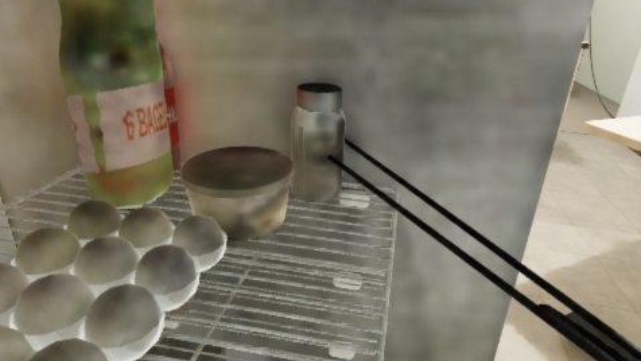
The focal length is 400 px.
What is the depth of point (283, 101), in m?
0.527
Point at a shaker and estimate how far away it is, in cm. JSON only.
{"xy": [317, 175], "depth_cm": 47.7}
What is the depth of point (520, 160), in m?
0.510
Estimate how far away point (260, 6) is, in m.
0.484
